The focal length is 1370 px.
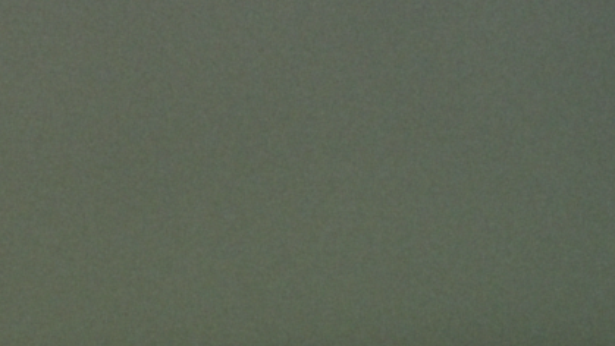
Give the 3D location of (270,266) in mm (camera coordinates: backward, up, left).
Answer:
(-1448, -99, 39)

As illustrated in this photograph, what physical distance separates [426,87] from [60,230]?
417mm

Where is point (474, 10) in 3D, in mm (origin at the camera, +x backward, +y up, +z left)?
(-1368, 163, -168)

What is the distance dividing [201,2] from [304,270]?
301 mm

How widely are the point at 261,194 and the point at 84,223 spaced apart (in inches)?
7.60

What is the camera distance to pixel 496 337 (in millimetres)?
1448

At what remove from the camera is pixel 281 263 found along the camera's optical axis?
4.745ft

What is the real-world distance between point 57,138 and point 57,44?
0.099 meters

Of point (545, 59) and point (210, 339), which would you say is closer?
point (545, 59)

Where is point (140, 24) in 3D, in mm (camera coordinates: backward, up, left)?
(-1400, 152, 171)

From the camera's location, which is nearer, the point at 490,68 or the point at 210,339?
the point at 490,68

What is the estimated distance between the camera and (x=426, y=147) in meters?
1.405

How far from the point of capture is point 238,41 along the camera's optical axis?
139.6 cm

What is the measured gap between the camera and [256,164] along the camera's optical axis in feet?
4.671

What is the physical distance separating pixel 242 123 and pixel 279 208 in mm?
98

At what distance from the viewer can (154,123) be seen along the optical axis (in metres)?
1.422

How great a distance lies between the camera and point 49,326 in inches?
58.37

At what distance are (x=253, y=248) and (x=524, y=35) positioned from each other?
14.15 inches

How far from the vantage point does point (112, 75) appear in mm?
1415

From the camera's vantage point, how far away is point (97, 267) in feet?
4.800
